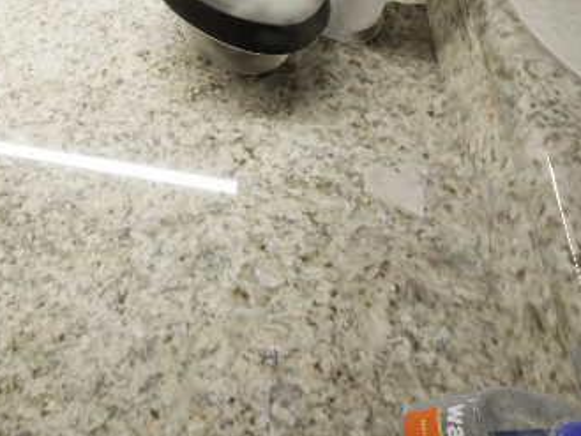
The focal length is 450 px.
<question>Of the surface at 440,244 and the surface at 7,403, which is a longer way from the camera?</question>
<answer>the surface at 440,244</answer>
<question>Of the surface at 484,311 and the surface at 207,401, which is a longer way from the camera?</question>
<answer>the surface at 484,311</answer>
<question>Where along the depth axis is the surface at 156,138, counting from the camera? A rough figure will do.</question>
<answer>0.49 metres</answer>
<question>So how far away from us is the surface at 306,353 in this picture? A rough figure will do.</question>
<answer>0.44 metres</answer>
